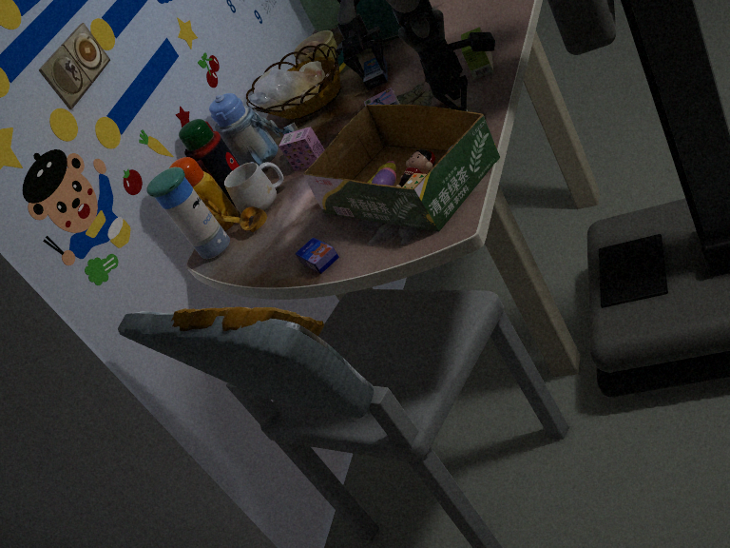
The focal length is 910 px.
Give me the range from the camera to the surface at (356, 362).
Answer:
Roughly 1.89 m.
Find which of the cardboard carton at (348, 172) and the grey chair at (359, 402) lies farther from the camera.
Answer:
The cardboard carton.
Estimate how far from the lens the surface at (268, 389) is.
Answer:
Roughly 1.64 m.
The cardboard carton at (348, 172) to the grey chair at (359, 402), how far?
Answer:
Roughly 0.50 m.
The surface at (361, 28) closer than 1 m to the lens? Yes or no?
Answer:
No.
